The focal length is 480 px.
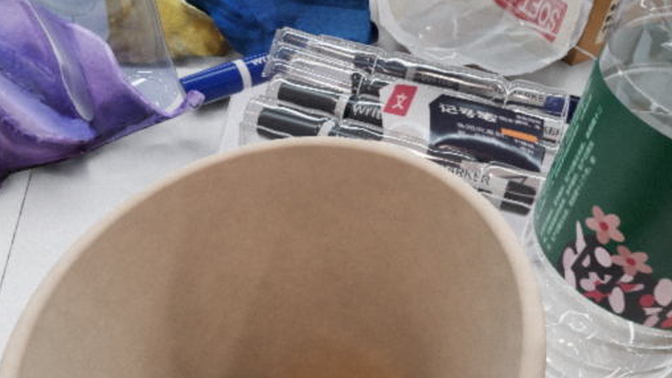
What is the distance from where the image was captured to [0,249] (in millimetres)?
223

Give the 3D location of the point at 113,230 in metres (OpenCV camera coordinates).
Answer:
(-0.037, 0.007, 0.082)

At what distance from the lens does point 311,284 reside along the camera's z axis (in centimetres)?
11.5

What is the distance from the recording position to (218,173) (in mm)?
92

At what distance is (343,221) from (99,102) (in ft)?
0.688

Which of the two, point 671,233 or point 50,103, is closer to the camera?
point 671,233

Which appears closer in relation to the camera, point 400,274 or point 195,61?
point 400,274

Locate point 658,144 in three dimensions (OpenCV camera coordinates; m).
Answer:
(0.066, -0.009, 0.095)

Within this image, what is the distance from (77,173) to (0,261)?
2.21 inches

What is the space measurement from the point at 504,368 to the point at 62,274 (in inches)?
2.60

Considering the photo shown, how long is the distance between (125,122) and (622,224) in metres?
0.240

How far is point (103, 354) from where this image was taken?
81mm

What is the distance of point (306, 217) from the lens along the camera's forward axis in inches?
4.04

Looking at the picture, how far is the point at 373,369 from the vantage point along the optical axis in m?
0.133

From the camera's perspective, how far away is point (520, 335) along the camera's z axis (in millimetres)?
58

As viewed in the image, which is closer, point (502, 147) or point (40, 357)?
point (40, 357)

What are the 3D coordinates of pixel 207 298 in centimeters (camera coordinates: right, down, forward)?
(-2.7, 2.3, 10.4)

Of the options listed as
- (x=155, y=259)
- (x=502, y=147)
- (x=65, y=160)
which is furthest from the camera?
(x=65, y=160)

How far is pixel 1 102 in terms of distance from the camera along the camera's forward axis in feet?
0.723

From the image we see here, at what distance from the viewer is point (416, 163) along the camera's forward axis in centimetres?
8.3

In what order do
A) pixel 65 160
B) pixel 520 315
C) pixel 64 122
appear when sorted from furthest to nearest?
1. pixel 64 122
2. pixel 65 160
3. pixel 520 315
